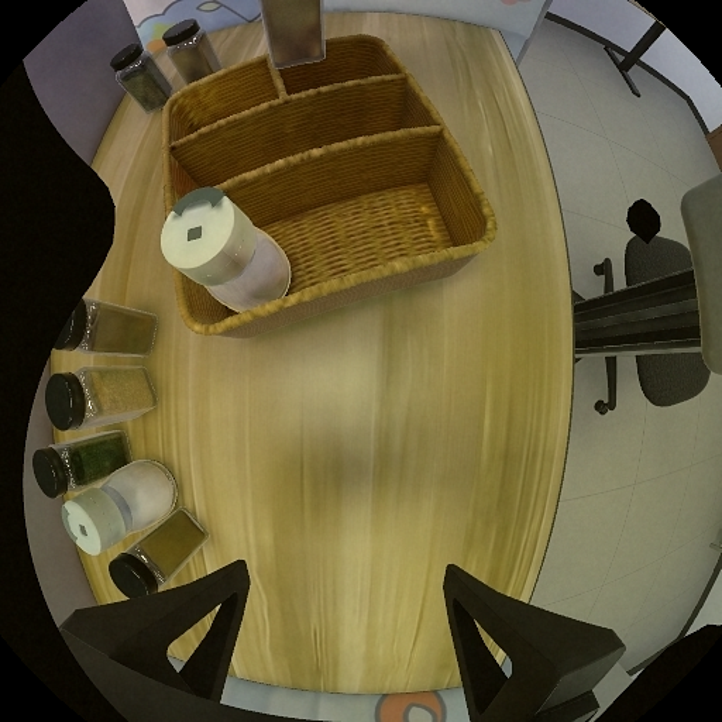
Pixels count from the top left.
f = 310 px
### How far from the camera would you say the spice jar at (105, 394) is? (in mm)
The spice jar at (105, 394) sits about 183 mm away.

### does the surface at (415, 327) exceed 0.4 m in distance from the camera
No.

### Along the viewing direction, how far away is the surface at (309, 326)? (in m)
Depth: 0.253 m.

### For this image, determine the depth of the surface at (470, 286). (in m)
0.253 m from the camera.

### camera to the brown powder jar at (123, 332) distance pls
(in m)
About 0.206 m.

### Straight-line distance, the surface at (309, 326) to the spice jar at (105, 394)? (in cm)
They're about 17.9 cm apart.

